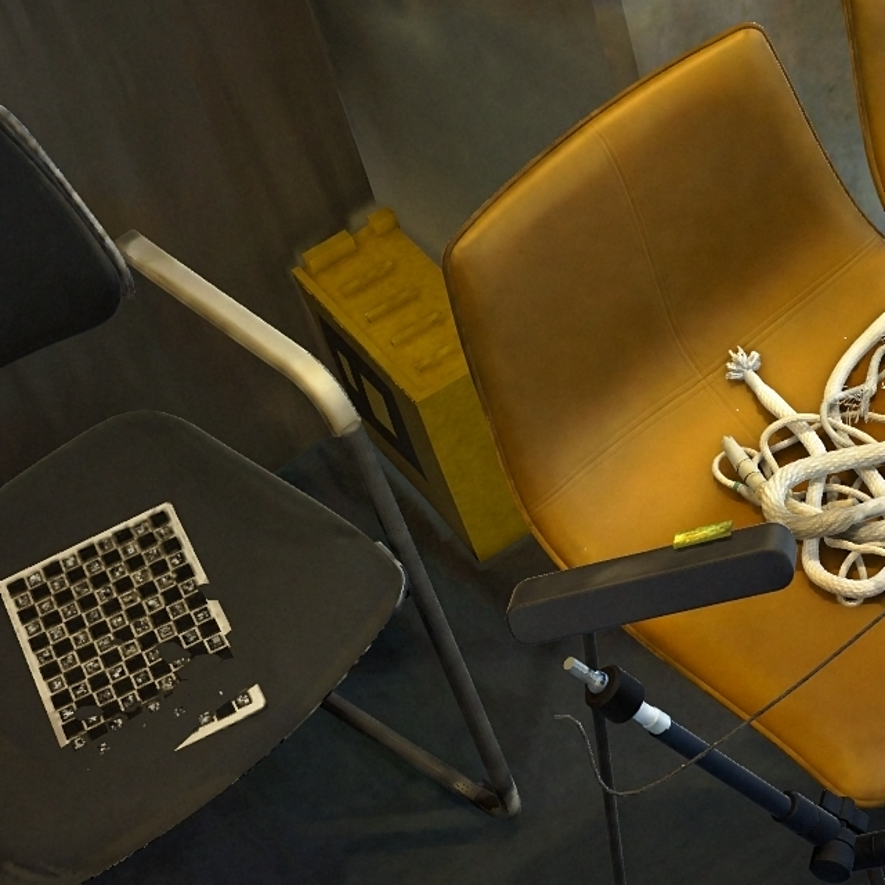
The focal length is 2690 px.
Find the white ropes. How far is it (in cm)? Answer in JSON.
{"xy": [764, 458], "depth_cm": 227.0}
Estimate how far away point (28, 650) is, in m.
2.661
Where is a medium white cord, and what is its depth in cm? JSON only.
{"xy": [869, 389], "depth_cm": 228.1}
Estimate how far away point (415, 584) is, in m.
2.673
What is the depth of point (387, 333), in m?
3.096
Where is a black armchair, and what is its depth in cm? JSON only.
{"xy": [303, 584], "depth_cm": 262.4}
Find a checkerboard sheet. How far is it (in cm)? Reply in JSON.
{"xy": [150, 570], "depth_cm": 269.3}
